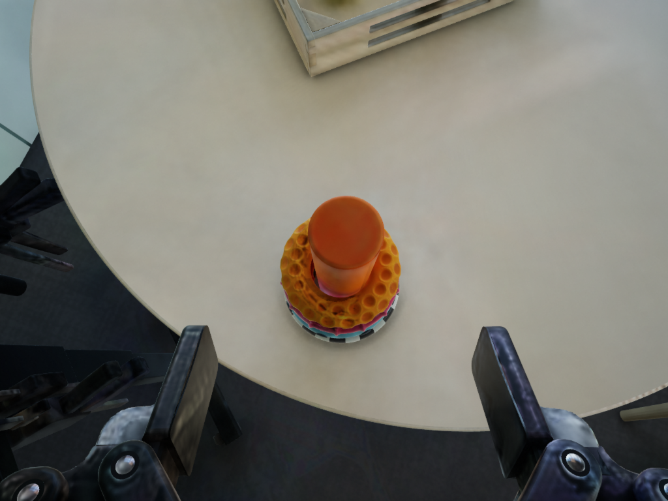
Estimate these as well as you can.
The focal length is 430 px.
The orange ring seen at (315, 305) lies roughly 15.3 cm from the fingertips.
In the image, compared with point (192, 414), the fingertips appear higher.
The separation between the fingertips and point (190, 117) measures 37.3 cm.
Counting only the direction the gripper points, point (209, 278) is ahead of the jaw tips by 20.2 cm.
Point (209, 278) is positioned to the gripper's left.
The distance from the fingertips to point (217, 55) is 41.5 cm.
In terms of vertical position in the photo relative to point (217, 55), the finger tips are further down.
